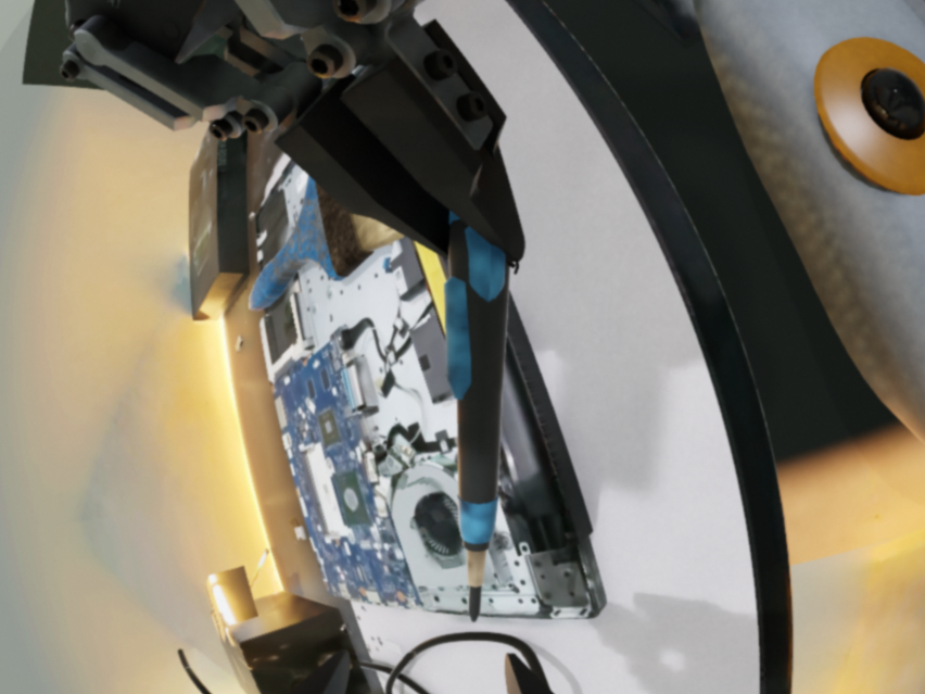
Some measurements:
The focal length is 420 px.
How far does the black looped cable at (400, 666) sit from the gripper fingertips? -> The gap is 23.7 centimeters.
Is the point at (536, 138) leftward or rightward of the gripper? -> right
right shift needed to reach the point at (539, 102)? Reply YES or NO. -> YES
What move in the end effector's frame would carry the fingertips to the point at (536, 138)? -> It's 4.9 centimeters right, 18.0 centimeters up and 9.1 centimeters forward.
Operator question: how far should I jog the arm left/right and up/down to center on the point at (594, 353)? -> Move 6.7 centimeters right and 7.6 centimeters up.
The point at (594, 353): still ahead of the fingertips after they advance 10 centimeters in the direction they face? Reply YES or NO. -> NO
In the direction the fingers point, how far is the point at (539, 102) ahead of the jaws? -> 8.7 centimeters or so.
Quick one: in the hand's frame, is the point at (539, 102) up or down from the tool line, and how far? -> In the gripper's frame, the vertical correction needed to align with the point at (539, 102) is 19.9 centimeters up.
